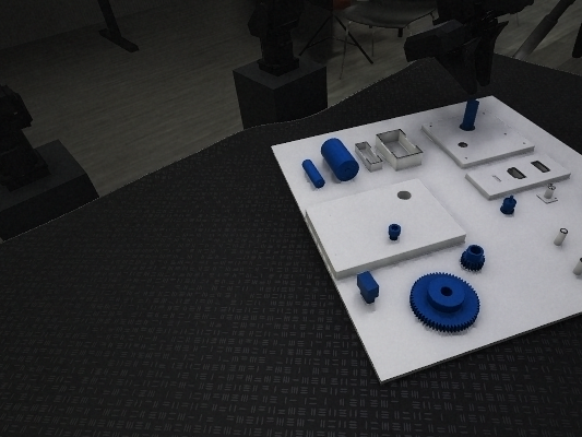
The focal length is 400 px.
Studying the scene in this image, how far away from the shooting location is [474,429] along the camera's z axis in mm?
306

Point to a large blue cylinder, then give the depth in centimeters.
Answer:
[341, 162], 51.1 centimeters

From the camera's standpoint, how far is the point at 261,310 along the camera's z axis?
403 millimetres

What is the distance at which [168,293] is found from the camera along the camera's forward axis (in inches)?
16.92

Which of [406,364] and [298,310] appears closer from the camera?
[406,364]

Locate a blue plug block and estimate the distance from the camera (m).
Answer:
(369, 293), 0.373 m

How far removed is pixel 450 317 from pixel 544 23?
2.639 feet

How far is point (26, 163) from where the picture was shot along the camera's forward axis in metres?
0.584

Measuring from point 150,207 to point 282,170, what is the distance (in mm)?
184

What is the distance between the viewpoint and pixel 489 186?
486 millimetres

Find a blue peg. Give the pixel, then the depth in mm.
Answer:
(471, 109), 558 mm

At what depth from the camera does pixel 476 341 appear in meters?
0.351

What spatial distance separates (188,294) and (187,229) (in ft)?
0.329

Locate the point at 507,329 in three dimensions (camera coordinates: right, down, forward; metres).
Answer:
(0.194, 0.100, 0.356)

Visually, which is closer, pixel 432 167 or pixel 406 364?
pixel 406 364

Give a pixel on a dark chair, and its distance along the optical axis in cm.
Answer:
[379, 13], 221.4 cm

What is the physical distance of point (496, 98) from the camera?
25.77 inches

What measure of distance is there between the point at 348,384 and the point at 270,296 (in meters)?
0.119

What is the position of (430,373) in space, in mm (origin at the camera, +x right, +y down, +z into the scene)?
(119, 132, 341)

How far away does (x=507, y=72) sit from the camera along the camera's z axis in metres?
0.733

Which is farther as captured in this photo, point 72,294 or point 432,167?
point 432,167
